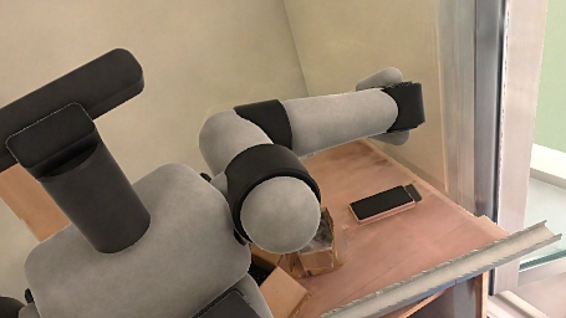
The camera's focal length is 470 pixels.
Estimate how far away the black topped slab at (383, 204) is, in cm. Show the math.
Actual span ≈ 16.2 cm
Opposite edges: (352, 216), (410, 195)
Span in the image = sqrt((410 - 352)^2 + (216 - 195)^2) = 62 px
Depth = focal length * actual span / span in the image = 470 * 16.2 / 62 = 122.8 cm
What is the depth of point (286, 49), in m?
1.609
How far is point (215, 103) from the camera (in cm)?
154.7
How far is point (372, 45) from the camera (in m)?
1.270
